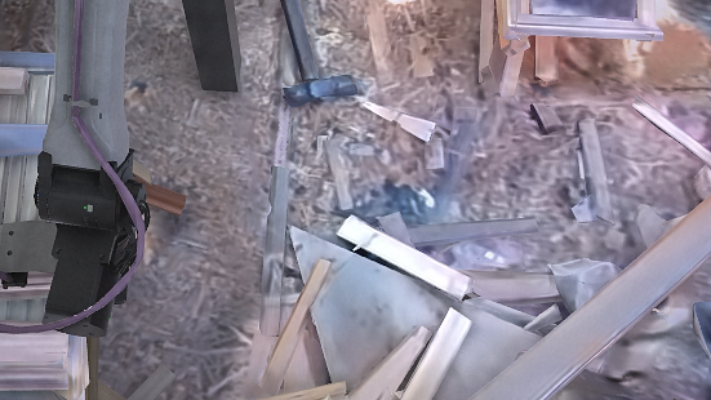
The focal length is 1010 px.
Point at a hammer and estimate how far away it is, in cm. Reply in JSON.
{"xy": [305, 60], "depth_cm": 158.7}
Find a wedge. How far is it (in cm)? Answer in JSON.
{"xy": [407, 121], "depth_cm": 156.9}
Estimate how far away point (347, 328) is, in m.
1.400
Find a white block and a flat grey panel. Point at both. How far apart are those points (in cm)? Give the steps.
White block: at (368, 235), depth ≈ 146.9 cm
Flat grey panel: at (383, 314), depth ≈ 140.7 cm
Offset in the image plane ≈ 10.6 cm
Depth offset = 146.9 - 140.7 = 6.2 cm
Total distance = √(offset in the image plane² + depth offset²) = √(10.6² + 6.2²) = 12.3 cm
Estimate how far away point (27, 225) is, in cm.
99.5
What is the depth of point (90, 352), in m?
1.092
